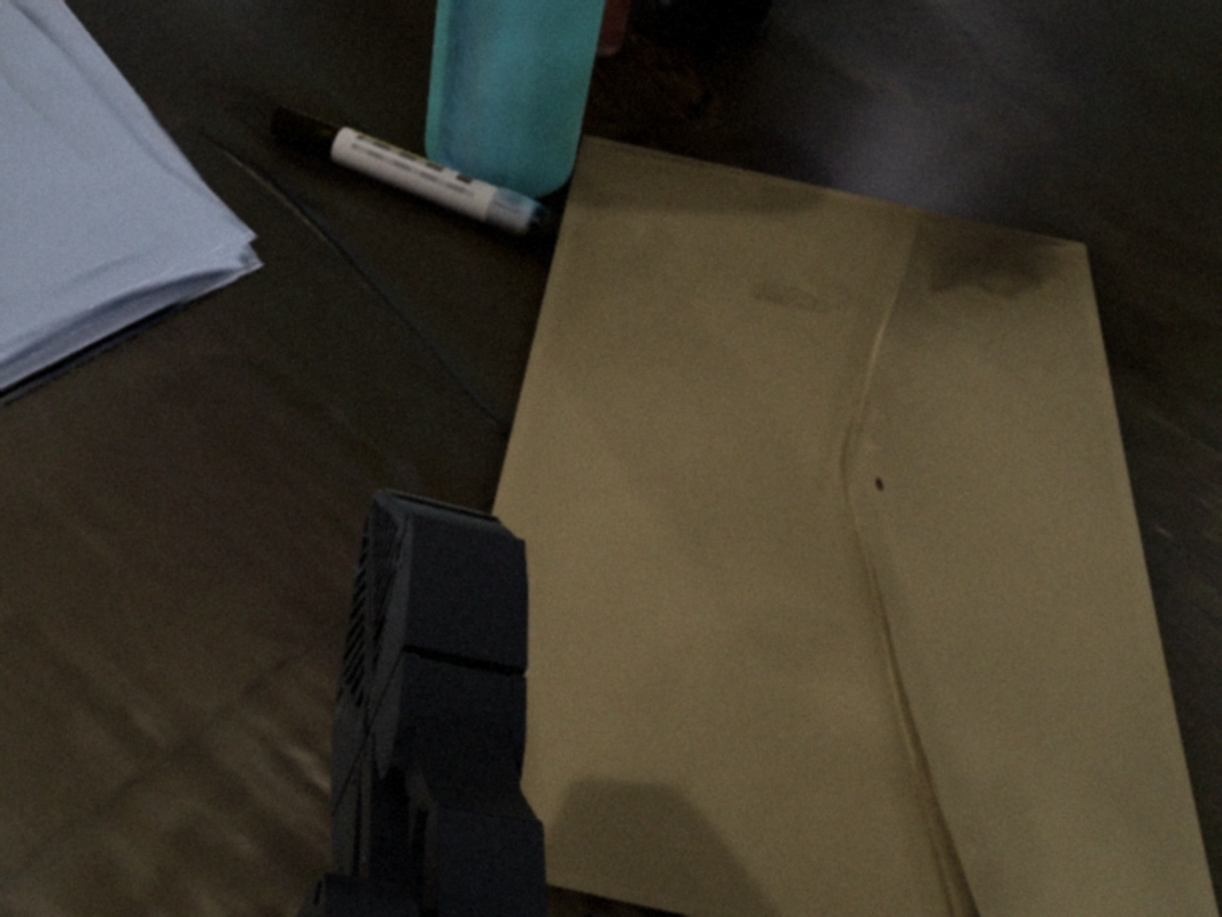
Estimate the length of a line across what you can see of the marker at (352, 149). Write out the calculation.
Actual size ≈ 10.7 cm
Endpoints: (272, 117), (488, 204)
Size in the image = √((488 − 272)² + (204 − 117)²) = 233 px
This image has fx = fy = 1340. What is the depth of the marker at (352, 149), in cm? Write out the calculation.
Depth = focal length × actual size ÷ size in the image = 1340 × 10.7 ÷ 233 = 61.5 cm
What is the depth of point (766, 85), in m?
0.711
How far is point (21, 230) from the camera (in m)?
0.524
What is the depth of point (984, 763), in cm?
43.9
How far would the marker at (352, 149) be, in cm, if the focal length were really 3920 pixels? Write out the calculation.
Depth = focal length × actual size ÷ size in the image = 3920 × 10.7 ÷ 233 = 180.0 cm
